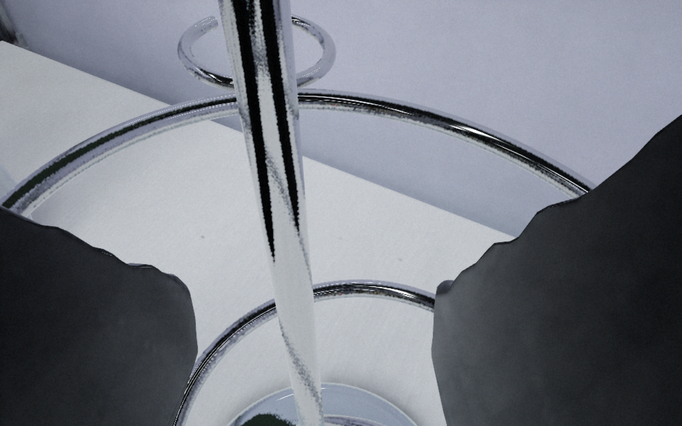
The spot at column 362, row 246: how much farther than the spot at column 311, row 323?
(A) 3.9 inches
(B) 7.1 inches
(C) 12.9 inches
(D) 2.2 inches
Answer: (C) 12.9 inches
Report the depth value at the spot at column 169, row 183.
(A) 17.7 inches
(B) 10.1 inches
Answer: (A) 17.7 inches
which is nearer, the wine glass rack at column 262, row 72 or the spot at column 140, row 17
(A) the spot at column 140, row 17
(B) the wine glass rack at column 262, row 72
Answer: (B) the wine glass rack at column 262, row 72
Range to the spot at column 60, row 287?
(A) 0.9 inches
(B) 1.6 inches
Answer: (B) 1.6 inches
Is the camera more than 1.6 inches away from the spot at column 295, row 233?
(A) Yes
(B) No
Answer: (A) Yes
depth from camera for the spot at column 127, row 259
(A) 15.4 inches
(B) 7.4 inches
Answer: (A) 15.4 inches
